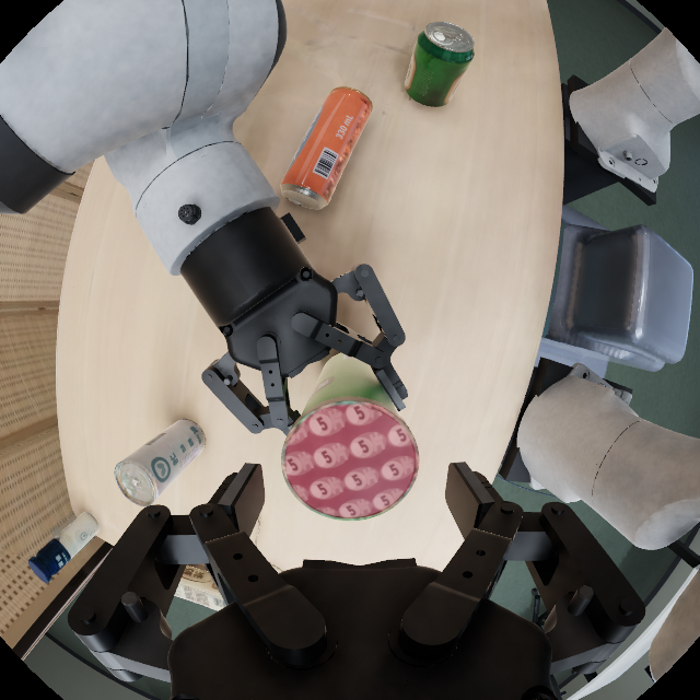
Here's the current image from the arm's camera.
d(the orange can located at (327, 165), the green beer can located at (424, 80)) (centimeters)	16.8
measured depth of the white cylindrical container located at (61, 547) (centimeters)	28.0
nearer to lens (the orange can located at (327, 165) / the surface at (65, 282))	orange can located at (327, 165)
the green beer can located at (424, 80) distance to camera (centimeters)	25.8
